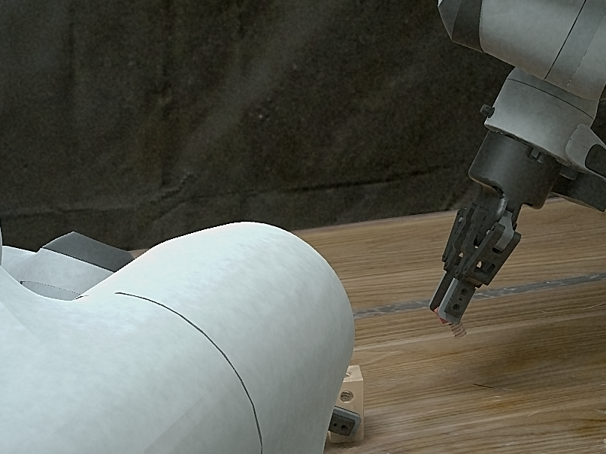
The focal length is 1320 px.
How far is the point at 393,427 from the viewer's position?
1200 millimetres

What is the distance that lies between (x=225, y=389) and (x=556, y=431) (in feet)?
2.470

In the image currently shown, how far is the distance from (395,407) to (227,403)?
0.764 metres

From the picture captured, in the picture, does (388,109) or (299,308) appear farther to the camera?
(388,109)

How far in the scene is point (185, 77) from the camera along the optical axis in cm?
158.0

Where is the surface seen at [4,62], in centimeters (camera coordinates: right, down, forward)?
(-34.4, -19.0, 152.0)

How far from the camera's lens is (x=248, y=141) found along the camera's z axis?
1627mm

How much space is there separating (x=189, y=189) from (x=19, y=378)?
118.6 cm

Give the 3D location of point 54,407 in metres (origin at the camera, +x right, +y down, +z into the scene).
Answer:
(-0.082, 0.060, 0.438)

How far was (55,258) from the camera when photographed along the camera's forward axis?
1007 millimetres

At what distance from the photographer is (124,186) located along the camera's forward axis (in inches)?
63.20

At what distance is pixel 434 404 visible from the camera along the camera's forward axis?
48.75 inches

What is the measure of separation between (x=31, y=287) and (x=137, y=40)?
23.79 inches

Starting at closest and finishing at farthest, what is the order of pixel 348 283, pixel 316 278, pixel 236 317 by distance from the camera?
pixel 236 317, pixel 316 278, pixel 348 283

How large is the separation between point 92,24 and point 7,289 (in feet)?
3.565

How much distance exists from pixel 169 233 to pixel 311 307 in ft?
3.619

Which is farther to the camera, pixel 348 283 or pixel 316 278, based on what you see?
pixel 348 283

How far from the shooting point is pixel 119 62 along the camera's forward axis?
61.17 inches

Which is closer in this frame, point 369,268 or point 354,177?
point 369,268

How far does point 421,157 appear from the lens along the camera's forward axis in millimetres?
1707

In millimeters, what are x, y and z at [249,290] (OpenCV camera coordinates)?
(-21, 26, 531)

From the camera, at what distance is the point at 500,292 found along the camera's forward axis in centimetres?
147.1

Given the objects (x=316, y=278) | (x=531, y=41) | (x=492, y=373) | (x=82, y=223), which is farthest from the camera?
(x=82, y=223)
